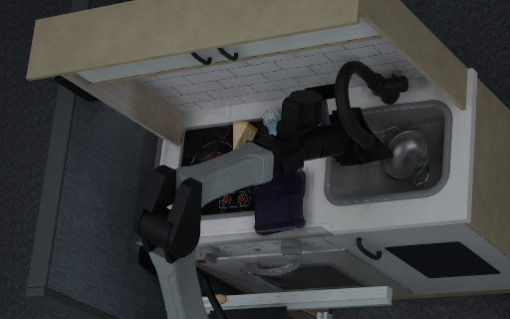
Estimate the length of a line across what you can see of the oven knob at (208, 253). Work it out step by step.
Real span ≈ 4.1 cm
Opposite edges: (199, 251), (220, 256)
Span in the image = √((220 - 199)² + (256 - 251)²) = 22 px
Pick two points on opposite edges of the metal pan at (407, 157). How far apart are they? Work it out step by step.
Real span ≈ 9.0 cm
Opposite edges: (405, 130), (405, 180)
Span in the image = 180 - 130 = 50 px
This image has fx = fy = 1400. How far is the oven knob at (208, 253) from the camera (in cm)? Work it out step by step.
Depth = focal length · real span / span in the image = 1400 · 4.1 / 22 = 260.9 cm
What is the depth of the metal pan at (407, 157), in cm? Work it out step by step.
Depth = focal length · real span / span in the image = 1400 · 9.0 / 50 = 252.0 cm
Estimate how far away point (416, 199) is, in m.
2.422
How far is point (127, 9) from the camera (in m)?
2.337
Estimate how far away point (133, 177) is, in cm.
281.4
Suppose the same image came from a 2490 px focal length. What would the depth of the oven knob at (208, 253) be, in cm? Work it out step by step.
Depth = focal length · real span / span in the image = 2490 · 4.1 / 22 = 464.0 cm
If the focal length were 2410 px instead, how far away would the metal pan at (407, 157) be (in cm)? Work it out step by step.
Depth = focal length · real span / span in the image = 2410 · 9.0 / 50 = 433.8 cm
